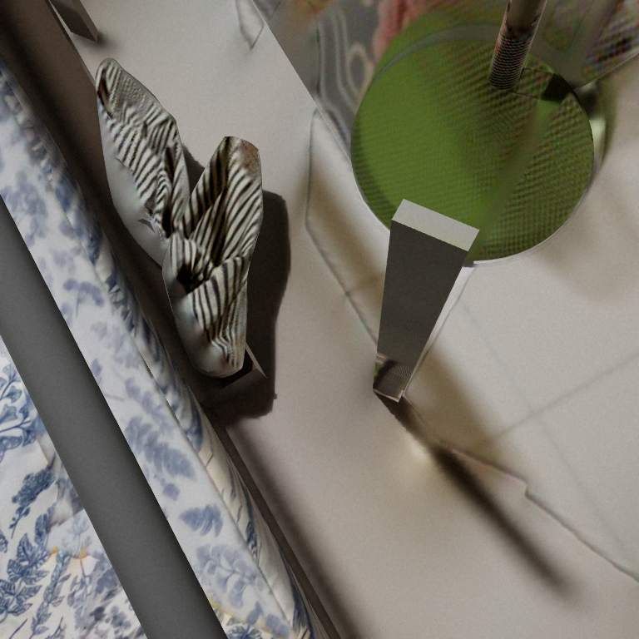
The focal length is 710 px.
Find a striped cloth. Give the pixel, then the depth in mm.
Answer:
(153, 160), 939 mm

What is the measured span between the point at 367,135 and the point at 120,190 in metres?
0.365

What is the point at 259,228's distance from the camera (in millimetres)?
910

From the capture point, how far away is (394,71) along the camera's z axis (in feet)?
3.504

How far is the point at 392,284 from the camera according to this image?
44.4 cm

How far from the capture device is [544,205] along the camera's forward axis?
100.2 cm

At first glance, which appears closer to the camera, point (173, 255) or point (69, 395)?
point (69, 395)

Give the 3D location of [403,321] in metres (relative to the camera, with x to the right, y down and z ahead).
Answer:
(0.061, 0.002, 0.523)

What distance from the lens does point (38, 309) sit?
33.0cm

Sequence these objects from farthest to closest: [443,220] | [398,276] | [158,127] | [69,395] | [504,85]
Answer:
1. [504,85]
2. [158,127]
3. [398,276]
4. [443,220]
5. [69,395]

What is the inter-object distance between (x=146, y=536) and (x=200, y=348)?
57.7cm

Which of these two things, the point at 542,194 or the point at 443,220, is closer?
the point at 443,220

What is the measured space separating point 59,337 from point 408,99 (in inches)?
32.89

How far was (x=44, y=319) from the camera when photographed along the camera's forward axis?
0.329 m

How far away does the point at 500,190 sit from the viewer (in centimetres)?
100.7

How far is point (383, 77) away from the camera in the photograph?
3.503ft

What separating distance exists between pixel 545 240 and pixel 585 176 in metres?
0.108

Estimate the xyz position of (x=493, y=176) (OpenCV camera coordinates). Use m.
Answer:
(0.248, -0.203, 1.011)
